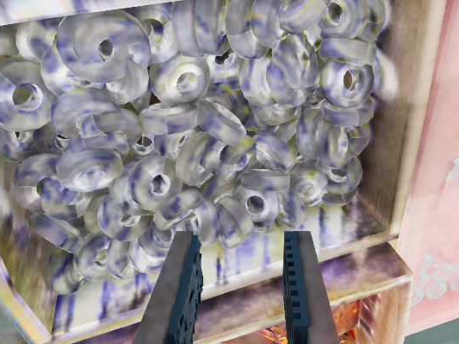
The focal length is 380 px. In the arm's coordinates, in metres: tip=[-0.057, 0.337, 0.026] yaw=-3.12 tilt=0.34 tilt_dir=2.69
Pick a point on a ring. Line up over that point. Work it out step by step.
Ring: pixel (36, 106)
Where the gripper would land: (217, 189)
Gap right in the image ~ -0.058 m
Gap up in the image ~ 0.050 m
Image right, in the arm's axes = (cos(yaw), sin(yaw)) = (cos(-3.12), sin(-3.12)) = (-1.000, -0.022)
Image up, in the arm's axes = (-sin(yaw), cos(yaw)) = (0.022, -1.000)
Move = gap right * image right + gap up * image up = -0.058 * (-1.000, -0.022) + 0.050 * (0.022, -1.000) = (0.059, -0.049) m
Target = tip + move = (-0.057, 0.337) + (0.059, -0.049) = (0.002, 0.288) m
Distance to move = sqrt(0.059**2 + (-0.049)**2) = 0.077 m
Already lined up (within 0.02 m)? 0.077 >= 0.02, so no
